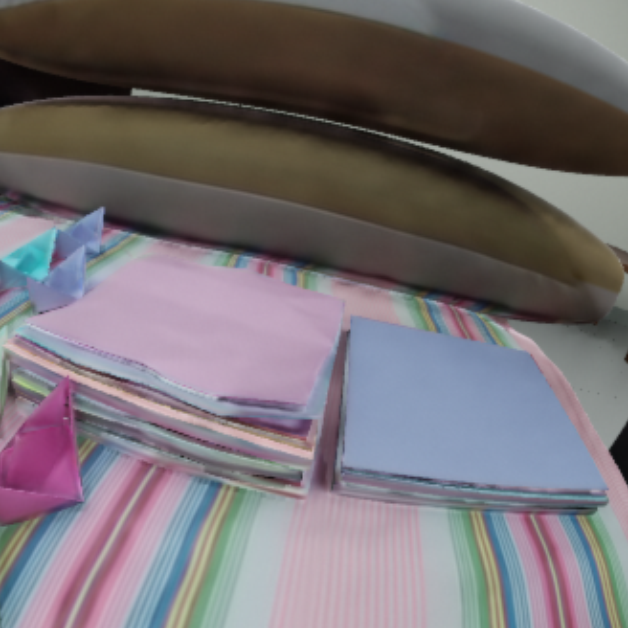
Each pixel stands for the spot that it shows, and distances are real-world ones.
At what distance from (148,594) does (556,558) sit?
0.546ft

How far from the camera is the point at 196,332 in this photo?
199mm

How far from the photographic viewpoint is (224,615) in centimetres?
11.8

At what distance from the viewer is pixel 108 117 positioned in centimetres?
35.0

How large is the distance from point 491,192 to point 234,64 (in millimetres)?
249

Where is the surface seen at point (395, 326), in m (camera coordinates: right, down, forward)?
(0.055, 0.009, 0.289)

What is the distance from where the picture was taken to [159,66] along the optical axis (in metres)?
0.329

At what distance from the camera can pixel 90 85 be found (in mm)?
654

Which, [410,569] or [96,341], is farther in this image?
[96,341]

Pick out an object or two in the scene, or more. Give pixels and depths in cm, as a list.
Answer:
- brown cushion (211, 163): 35.5 cm

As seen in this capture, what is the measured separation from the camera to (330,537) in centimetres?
15.5

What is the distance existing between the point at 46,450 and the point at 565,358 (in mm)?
1692

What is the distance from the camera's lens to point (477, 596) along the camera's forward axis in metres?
0.131

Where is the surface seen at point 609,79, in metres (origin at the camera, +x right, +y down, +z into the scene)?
(0.249, -0.194, 0.263)

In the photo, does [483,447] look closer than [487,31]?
Yes

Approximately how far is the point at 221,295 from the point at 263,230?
15.1cm

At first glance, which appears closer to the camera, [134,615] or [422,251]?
[134,615]

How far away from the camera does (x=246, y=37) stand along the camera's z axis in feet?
0.973
